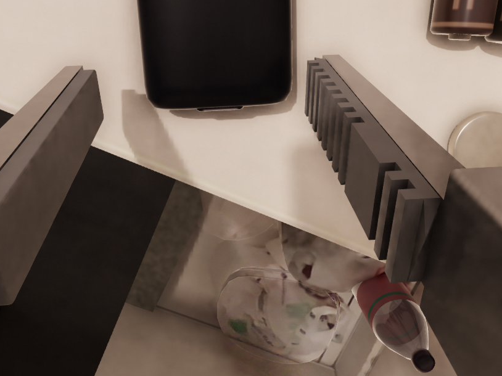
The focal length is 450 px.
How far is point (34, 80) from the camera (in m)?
0.120
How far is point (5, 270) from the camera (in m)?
0.051
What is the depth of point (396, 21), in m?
0.120
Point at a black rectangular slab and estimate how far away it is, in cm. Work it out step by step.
Position in the image: (198, 27)
Edge pixels: (137, 10), (291, 8)
Size in the image = √((291 − 137)² + (10 − 8)²) = 154 px
True size ≈ 3.4 cm
Depth = focal length × true size / size in the image = 450 × 3.4 / 154 = 9.9 cm
